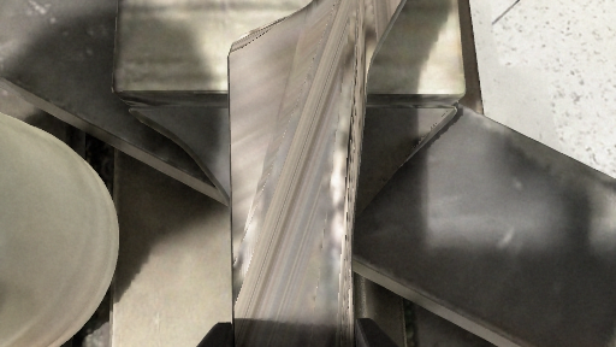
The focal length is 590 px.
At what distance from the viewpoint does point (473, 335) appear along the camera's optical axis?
21.8cm

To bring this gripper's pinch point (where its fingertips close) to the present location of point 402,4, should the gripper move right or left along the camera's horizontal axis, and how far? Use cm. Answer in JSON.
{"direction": "right", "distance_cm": 2.4}

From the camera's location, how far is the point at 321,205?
0.117 metres

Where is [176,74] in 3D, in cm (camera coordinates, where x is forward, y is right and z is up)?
(17.8, -4.0, 3.0)

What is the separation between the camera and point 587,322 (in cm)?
18.4

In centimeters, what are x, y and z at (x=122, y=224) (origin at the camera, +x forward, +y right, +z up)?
(21.4, -6.7, -1.9)

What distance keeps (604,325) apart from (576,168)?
51 millimetres

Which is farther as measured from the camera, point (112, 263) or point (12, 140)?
point (112, 263)

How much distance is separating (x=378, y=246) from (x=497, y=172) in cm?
4.7

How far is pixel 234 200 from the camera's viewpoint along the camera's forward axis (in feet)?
0.384

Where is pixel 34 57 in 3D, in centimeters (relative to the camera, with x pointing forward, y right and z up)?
(20.1, -9.3, 3.9)

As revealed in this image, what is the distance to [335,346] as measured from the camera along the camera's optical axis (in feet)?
0.363

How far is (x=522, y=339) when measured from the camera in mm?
182

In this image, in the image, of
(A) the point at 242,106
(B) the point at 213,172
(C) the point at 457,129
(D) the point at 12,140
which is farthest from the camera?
(C) the point at 457,129

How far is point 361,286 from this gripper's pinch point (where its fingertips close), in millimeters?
101

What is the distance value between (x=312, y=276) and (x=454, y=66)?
95mm

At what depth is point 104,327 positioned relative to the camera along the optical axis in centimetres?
21.7

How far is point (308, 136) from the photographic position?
121 millimetres

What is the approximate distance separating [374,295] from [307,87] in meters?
0.109

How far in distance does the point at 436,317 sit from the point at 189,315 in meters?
0.090

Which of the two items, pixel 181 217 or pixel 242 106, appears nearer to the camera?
pixel 242 106

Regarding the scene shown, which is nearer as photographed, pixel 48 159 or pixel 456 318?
pixel 48 159

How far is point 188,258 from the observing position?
212 millimetres

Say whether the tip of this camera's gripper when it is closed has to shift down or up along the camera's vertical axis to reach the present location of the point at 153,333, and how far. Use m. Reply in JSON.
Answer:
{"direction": "down", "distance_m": 0.022}

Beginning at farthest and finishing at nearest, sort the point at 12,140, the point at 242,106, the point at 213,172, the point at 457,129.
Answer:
the point at 457,129 → the point at 213,172 → the point at 12,140 → the point at 242,106

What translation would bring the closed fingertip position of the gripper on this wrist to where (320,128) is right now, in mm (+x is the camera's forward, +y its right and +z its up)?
(8, 5, 42)
